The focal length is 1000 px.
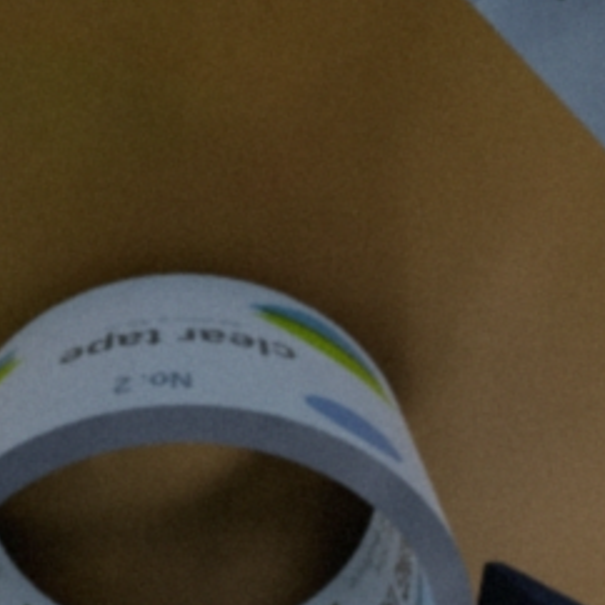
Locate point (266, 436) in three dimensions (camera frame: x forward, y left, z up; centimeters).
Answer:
(13.1, 0.5, -1.8)

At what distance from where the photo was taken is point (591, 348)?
0.186 metres

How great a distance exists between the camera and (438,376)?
0.185 meters

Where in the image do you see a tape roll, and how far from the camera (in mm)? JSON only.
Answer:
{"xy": [106, 368], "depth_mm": 139}

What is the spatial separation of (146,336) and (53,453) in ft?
0.086

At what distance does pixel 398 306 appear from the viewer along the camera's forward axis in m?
0.179

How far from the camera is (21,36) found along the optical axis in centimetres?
15.4

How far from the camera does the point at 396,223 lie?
173 millimetres

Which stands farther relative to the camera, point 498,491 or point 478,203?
point 498,491

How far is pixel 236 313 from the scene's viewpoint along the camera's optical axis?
0.520 ft

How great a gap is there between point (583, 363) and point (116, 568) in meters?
0.097

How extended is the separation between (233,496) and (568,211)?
0.256ft

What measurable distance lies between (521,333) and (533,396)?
13 mm

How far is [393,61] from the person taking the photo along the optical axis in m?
0.163

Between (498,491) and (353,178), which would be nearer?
(353,178)

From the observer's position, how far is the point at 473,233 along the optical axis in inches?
6.90

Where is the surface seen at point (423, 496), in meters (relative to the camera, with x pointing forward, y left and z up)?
(0.139, -0.017, -0.027)
